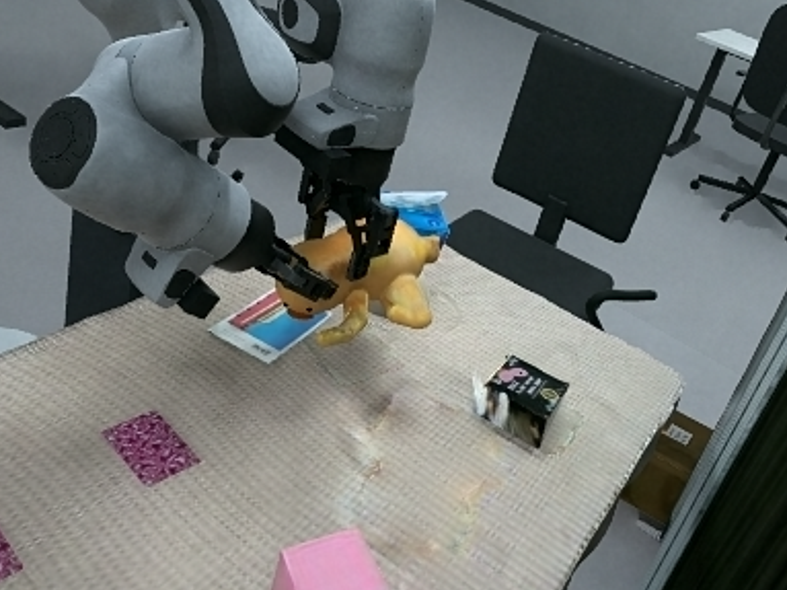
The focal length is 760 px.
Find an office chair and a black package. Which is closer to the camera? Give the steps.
Office chair: pixel (609, 142), depth ≈ 186.5 cm
Black package: pixel (533, 406), depth ≈ 93.3 cm
Compare the depths: 93.3 < 186.5
Answer: black package
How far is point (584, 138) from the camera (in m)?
1.89
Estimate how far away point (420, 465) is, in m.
0.85
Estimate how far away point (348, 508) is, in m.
0.77
